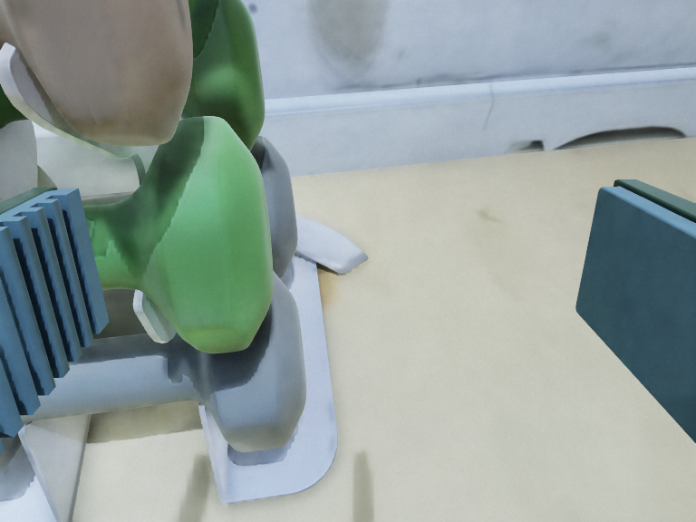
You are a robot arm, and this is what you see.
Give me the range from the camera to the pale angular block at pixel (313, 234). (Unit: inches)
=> 15.5 in.
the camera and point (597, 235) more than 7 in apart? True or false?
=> False.
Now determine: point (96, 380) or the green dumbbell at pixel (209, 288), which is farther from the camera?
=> Point (96, 380).
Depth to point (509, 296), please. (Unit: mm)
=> 387 mm.
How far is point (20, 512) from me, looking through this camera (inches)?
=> 11.1 in.
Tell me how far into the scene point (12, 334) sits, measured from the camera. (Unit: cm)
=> 6.1 cm.
